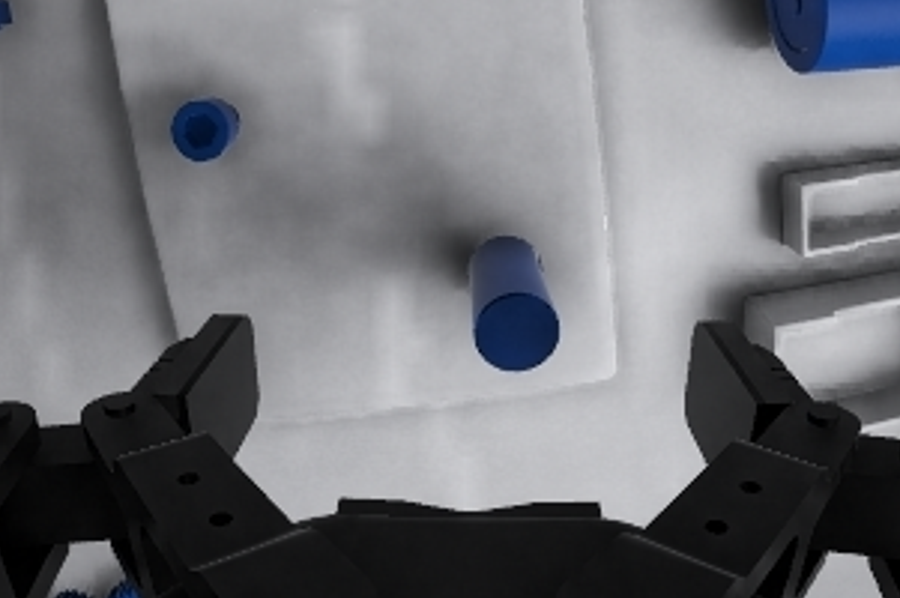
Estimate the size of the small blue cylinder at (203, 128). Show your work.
Physical size ≈ 1.4 cm
Edge pixels: (176, 143), (235, 113)
Apparent size = √((235 - 176)² + (143 - 113)²) = 66 px
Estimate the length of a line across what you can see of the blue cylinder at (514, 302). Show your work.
Physical size ≈ 1.5 cm
Edge pixels: (473, 306), (552, 300)
Apparent size = √((552 - 473)² + (306 - 300)²) = 79 px
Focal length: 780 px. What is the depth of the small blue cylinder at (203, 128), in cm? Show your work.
Distance = focal length × physical size / apparent size = 780 × 1.4 / 66 = 16.5 cm
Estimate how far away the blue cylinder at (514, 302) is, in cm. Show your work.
Distance = focal length × physical size / apparent size = 780 × 1.5 / 79 = 14.8 cm
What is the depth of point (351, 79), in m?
0.166
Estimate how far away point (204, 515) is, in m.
0.074
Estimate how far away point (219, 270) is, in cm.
17.8
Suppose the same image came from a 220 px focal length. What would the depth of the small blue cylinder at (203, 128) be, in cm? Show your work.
Distance = focal length × physical size / apparent size = 220 × 1.4 / 66 = 4.7 cm
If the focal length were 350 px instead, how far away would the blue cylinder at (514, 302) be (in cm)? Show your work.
Distance = focal length × physical size / apparent size = 350 × 1.5 / 79 = 6.6 cm
